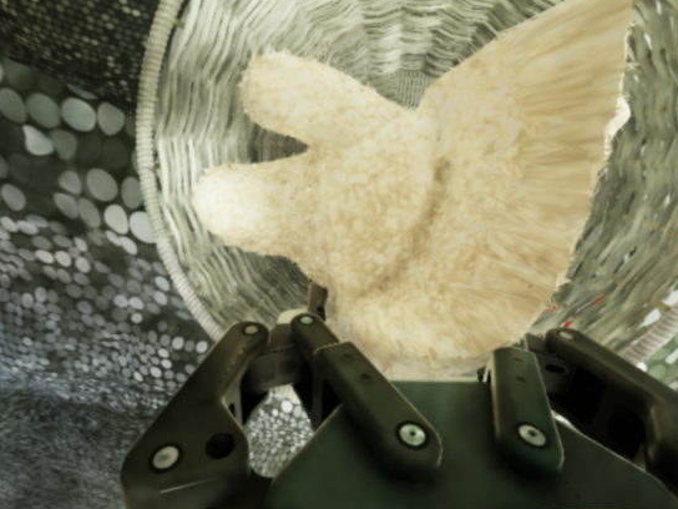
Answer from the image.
So which is further, the point at (100,468) or the cream plush toy seen at (476,242)?
point at (100,468)
Tell me how much more distant the point at (389,228) is than the point at (603,507). In cm, please. Number only.
7.7
Let me know the depth of the point at (535,232). In cm, please. Number only.
10.4
Report the depth value at the point at (524,203). In cm, please. Number only.
10.9
camera to the point at (71,19) distance pls
In cm, please. Number only.
27.5
What is the Euclidean distance between the point at (603,507) and the cream plush toy seen at (476,242)? In cm, please. Number only.
7.9
Distance of the point at (646,407) from the lens? In cm, please. Number only.
9.0
From the point at (389,228), how far is the point at (71,19)? In cm, please. Number only.
33.3
